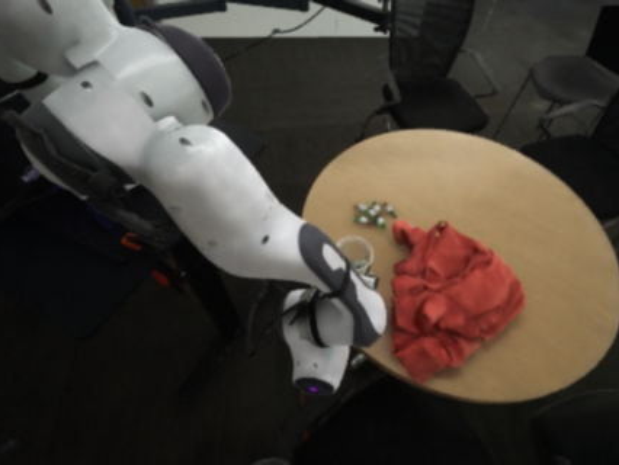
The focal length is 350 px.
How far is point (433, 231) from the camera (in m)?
0.882
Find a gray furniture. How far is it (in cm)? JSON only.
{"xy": [557, 82], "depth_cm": 188.9}
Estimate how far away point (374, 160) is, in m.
1.165
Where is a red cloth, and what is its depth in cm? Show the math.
Pixel: (461, 286)
Edges: (456, 367), (460, 232)
Span in the image = √((460 - 456)² + (367 - 232)²) = 135 px
True span ≈ 33.0 cm
Distance from the camera = focal length × true span / span in the image = 350 × 33.0 / 135 = 85.6 cm
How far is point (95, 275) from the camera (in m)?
0.671
